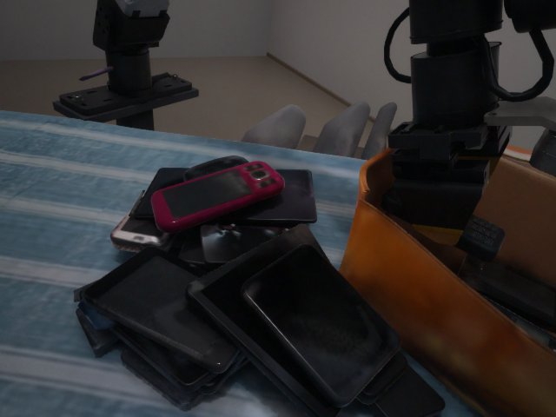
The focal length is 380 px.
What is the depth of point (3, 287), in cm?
28.9
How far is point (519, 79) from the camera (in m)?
1.291
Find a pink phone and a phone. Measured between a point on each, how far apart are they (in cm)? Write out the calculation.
Pink phone: pixel (208, 195), depth ≈ 30.7 cm
Phone: pixel (300, 292), depth ≈ 24.8 cm
Gap in the image plane ≈ 9.5 cm
Depth gap = 30.7 − 24.8 = 5.9 cm
Straight-line distance = √(gap in the image plane² + depth gap²) = √(9.5² + 5.9²) = 11.2 cm
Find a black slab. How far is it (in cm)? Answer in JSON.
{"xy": [200, 294], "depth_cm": 24.0}
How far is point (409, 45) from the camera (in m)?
1.647
